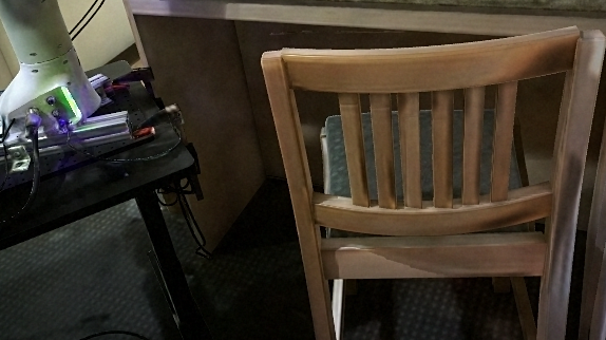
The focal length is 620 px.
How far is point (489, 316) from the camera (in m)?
1.718
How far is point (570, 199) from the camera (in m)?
1.010
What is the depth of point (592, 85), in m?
0.869
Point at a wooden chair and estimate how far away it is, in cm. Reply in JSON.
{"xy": [393, 226], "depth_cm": 105.6}
